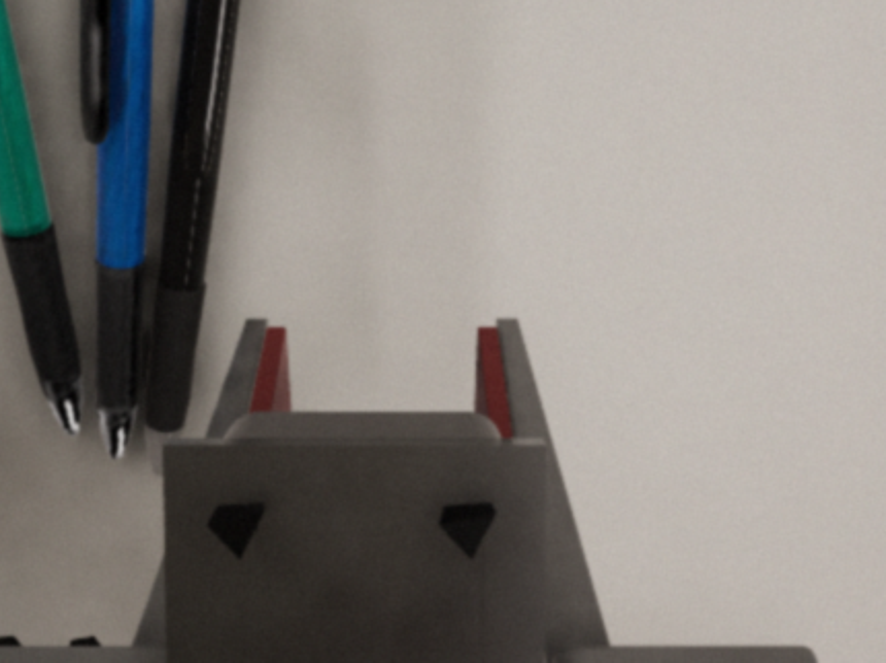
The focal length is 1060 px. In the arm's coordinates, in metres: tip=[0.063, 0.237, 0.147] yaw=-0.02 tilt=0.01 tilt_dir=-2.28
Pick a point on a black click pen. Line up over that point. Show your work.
Black click pen: pixel (207, 68)
Spot straight below the gripper: (389, 216)
Gap right in the picture ≈ -0.033 m
Gap up in the picture ≈ 0.038 m
Picture right, in the arm's axes = (cos(yaw), sin(yaw)) = (cos(-0.02), sin(-0.02)) = (1.000, -0.020)
Picture up, in the arm's axes = (-sin(yaw), cos(yaw)) = (0.020, 1.000)
Move = gap right × picture right + gap up × picture up = -0.033 × (1.000, -0.020) + 0.038 × (0.020, 1.000) = (-0.032, 0.039) m
Target = tip + move = (0.063, 0.237) + (-0.032, 0.039) = (0.031, 0.276) m
Distance to move = √((-0.032)² + 0.039²) = 0.050 m
Lined up already (within 0.02 m)? 0.050 ≥ 0.02, so no
